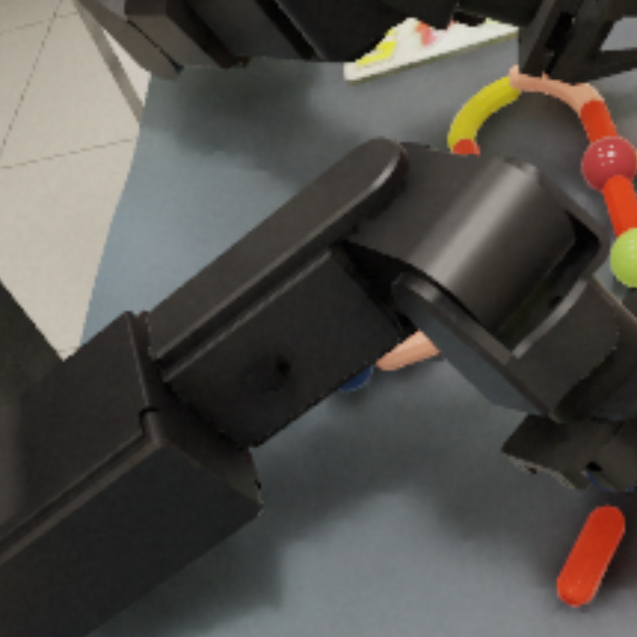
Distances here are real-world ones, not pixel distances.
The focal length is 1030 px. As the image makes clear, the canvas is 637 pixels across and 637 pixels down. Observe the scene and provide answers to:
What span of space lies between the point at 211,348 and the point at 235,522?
89mm

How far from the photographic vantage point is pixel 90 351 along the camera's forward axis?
20.34 inches

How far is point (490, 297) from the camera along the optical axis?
1.379 ft

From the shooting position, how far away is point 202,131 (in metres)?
0.887

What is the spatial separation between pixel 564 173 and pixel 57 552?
1.408ft

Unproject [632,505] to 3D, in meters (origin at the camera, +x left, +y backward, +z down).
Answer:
(-0.164, -0.533, 0.098)

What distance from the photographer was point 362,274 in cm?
50.2

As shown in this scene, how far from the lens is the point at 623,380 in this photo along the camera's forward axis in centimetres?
43.7

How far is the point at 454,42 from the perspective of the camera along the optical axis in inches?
33.28

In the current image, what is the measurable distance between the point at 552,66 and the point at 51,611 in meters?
0.418

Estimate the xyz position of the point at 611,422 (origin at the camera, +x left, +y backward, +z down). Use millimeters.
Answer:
(-123, -431, 44)

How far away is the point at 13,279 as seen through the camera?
6.931 ft

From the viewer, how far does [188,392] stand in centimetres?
48.8

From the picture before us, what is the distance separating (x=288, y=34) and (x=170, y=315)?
0.257 metres
